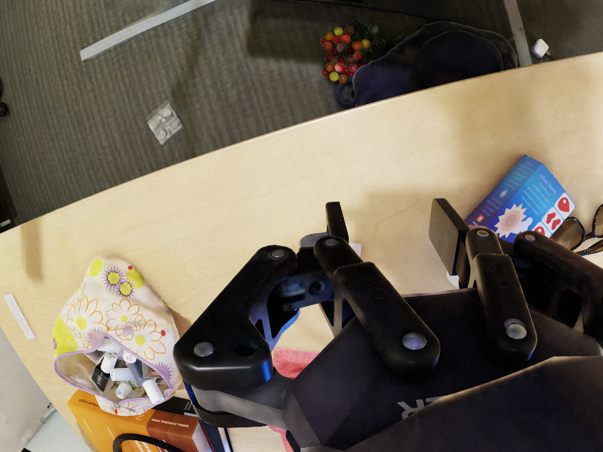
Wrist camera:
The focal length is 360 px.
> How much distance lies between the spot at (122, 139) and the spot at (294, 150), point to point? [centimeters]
105.5 centimeters
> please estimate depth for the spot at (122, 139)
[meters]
1.160 meters
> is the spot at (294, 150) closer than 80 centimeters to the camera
Yes
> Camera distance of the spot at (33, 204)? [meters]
1.328 meters
